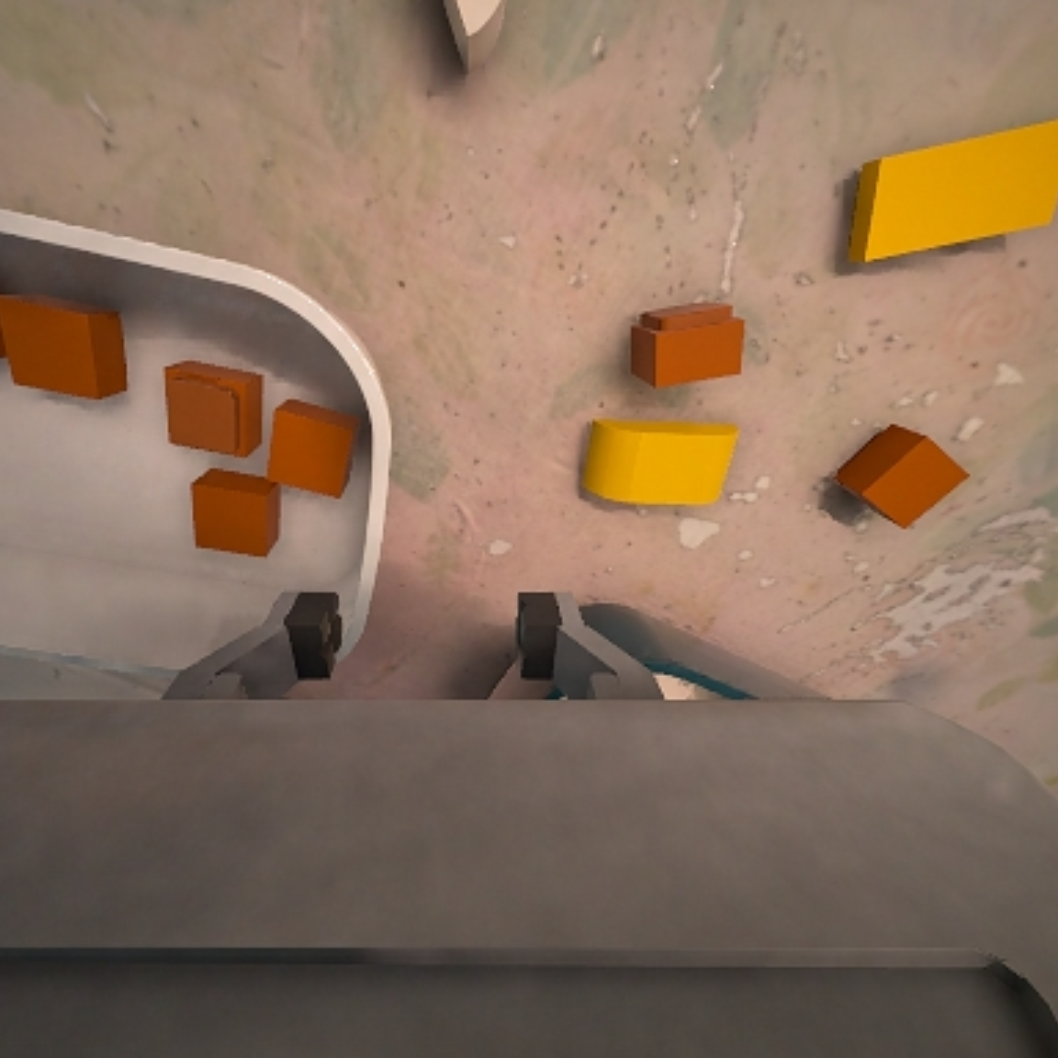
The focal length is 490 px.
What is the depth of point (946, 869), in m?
0.064
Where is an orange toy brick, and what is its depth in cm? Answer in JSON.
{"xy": [219, 395], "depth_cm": 19.3}
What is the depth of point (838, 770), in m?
0.076
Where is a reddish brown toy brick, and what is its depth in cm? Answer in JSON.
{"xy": [670, 348], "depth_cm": 18.1}
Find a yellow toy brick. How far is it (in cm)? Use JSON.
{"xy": [996, 163], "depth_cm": 17.0}
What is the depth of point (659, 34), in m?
0.165
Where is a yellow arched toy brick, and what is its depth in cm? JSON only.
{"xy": [615, 458], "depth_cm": 21.2}
